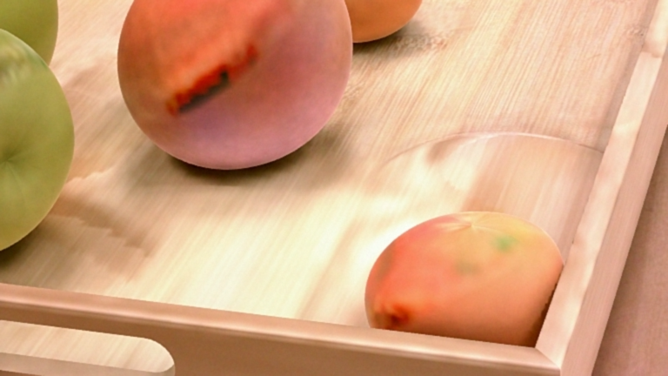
Could you check if the spot at (565, 375) is closer to the camera than 70 cm? Format: JSON
=> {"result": true}
Could you check if the spot at (219, 56) is closer to the camera than 50 cm? Format: JSON
=> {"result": false}
Could you check if the spot at (513, 362) is closer to the camera than 100 cm? Format: JSON
=> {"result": true}
Could you check if the spot at (522, 341) is closer to the camera than 35 cm? Format: JSON
=> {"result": false}
